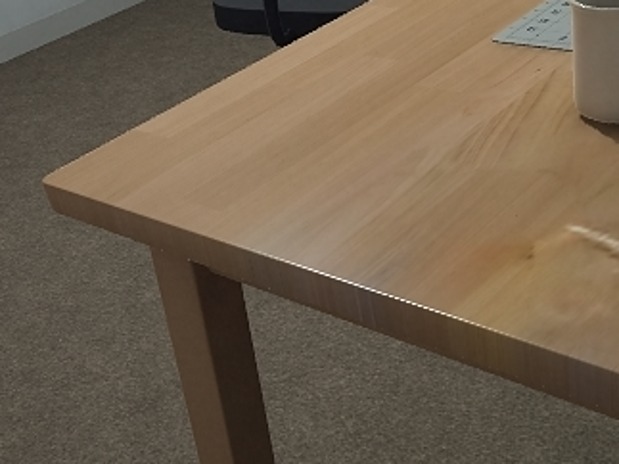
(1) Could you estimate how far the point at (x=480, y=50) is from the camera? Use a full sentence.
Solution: The scene depth at the point at (x=480, y=50) is 96.8 centimeters.
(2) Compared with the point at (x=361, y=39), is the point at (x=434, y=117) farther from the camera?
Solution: no
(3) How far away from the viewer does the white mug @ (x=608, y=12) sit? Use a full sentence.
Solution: From the viewpoint of this photo, the white mug @ (x=608, y=12) is 74.4 centimeters away.
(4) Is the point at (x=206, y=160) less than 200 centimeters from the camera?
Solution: yes
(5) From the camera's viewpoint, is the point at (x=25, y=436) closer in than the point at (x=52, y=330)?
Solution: yes
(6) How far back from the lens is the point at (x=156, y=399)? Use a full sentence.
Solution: From where the picture was taken, the point at (x=156, y=399) is about 176.3 centimeters away.
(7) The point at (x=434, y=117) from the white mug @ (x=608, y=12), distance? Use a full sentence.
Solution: The vector from the point at (x=434, y=117) to the white mug @ (x=608, y=12) has a length of 16.9 centimeters.
